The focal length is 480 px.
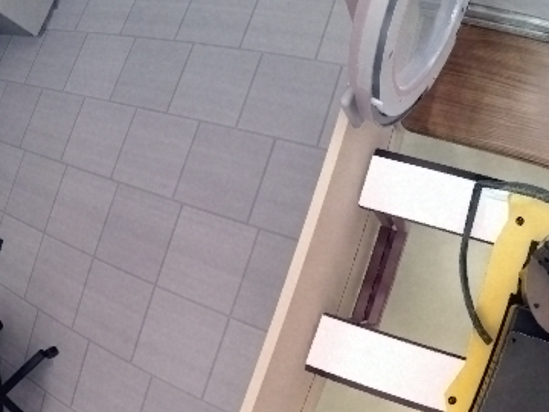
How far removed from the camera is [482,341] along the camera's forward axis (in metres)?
0.42

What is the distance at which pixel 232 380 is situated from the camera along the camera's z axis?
148.8 cm

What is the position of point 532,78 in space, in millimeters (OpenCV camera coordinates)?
(337, -162, 548)

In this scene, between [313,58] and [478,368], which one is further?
[313,58]

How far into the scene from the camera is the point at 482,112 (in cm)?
56.3

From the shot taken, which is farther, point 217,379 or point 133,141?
point 133,141

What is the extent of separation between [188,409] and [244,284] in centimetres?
47.8

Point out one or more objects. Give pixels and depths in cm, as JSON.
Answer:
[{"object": "washing machine door", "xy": [421, 19], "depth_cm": 37.5}]

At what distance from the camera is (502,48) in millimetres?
568

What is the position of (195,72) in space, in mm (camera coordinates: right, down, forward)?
(-298, -507, 1764)

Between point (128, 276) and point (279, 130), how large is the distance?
0.75 meters

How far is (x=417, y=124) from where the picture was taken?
588mm

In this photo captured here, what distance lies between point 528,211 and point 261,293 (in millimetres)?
1155

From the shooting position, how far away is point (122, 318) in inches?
65.32

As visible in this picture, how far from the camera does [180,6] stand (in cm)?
186.0

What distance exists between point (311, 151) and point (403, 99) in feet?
3.70

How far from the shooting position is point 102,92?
1900mm

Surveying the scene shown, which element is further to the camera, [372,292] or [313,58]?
[313,58]
